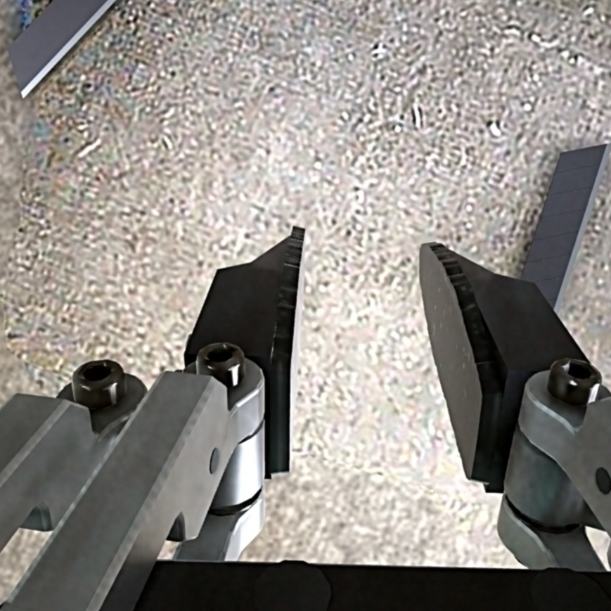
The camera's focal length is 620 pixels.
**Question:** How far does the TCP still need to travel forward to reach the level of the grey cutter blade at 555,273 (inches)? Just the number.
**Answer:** 3.7

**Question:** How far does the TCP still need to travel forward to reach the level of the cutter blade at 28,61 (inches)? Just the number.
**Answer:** 5.0

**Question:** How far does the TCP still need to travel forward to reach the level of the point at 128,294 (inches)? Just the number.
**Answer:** 3.6

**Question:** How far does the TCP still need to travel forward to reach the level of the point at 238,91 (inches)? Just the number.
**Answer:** 4.9

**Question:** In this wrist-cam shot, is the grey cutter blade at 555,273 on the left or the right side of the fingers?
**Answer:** right

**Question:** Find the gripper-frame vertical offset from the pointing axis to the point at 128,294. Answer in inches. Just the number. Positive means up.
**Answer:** -2.3

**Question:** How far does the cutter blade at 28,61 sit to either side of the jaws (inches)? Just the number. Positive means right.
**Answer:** -4.9

